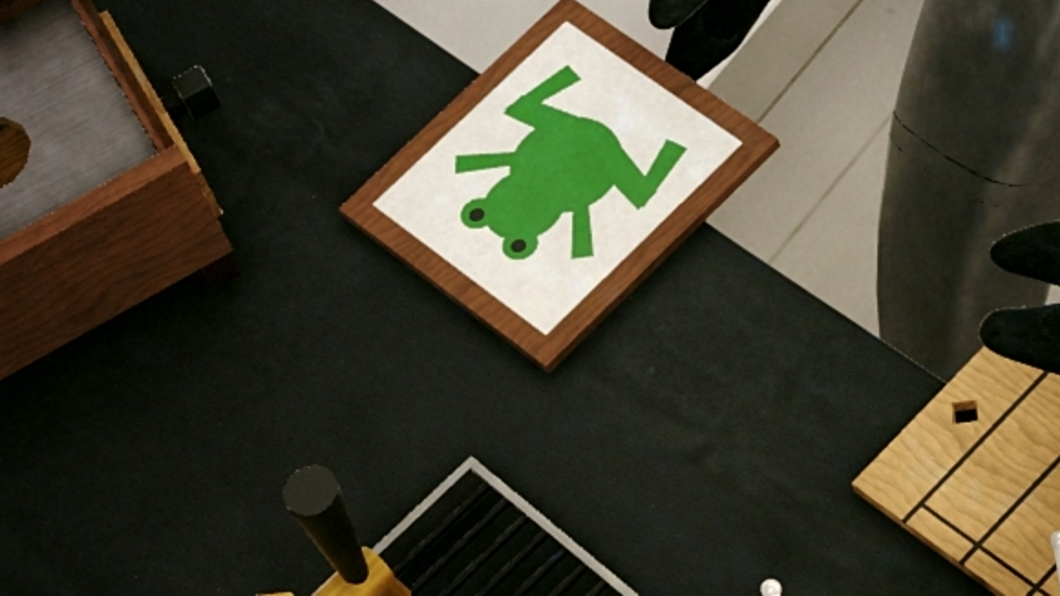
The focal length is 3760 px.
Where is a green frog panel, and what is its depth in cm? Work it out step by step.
Pixel: (463, 202)
Opposite edges: (442, 292), (673, 65)
Span in pixels = sqrt((673 - 442)**2 + (292 - 65)**2) = 324 px
True span ~ 14.3 cm
Depth = focal length * true span / span in pixels = 3760 * 14.3 / 324 = 166.0 cm
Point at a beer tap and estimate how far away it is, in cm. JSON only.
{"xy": [397, 547], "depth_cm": 150.6}
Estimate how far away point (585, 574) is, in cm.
150.4
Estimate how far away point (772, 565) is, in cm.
148.8
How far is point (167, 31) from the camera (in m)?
1.702
